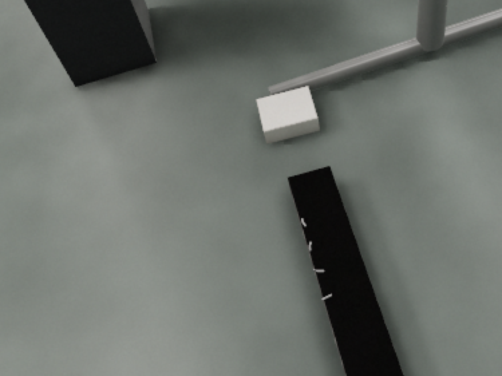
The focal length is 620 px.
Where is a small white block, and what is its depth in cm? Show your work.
Location: (292, 105)
Opposite edges: (261, 121), (314, 108)
Apparent size = sqrt((314 - 261)**2 + (121 - 108)**2) = 55 px
Physical size ~ 7.4 cm
Distance = focal length * physical size / apparent size = 620 * 7.4 / 55 = 83.4 cm
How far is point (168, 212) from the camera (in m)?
0.844
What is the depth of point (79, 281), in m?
0.817
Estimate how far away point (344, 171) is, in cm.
81.3
